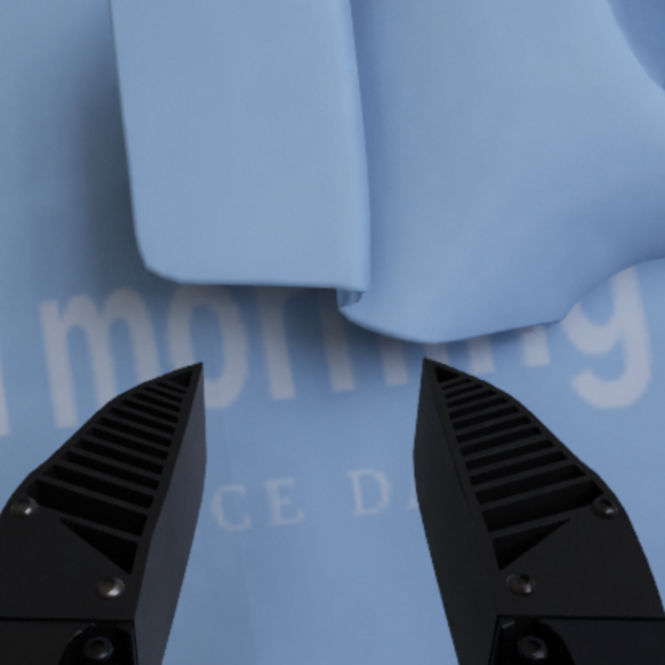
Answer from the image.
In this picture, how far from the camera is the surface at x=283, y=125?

Approximately 22.1cm.

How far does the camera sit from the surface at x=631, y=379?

Approximately 25.2cm.

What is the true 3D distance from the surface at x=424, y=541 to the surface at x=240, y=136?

Approximately 11.9cm.

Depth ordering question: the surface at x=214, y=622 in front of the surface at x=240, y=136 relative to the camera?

No.

